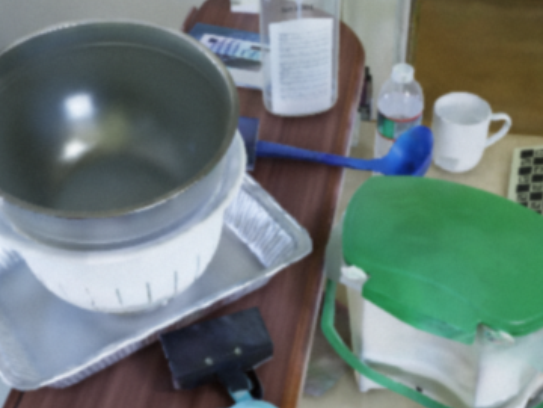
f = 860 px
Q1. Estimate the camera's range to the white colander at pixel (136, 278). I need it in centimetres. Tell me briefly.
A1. That's 80.8 centimetres.

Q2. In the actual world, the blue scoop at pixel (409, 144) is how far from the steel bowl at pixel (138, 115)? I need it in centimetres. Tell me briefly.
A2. Straight line: 35.6 centimetres.

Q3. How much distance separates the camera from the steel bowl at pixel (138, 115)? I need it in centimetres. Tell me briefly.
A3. Roughly 93.5 centimetres.

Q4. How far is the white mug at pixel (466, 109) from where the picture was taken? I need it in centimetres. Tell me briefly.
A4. The camera is 129.5 centimetres from the white mug at pixel (466, 109).

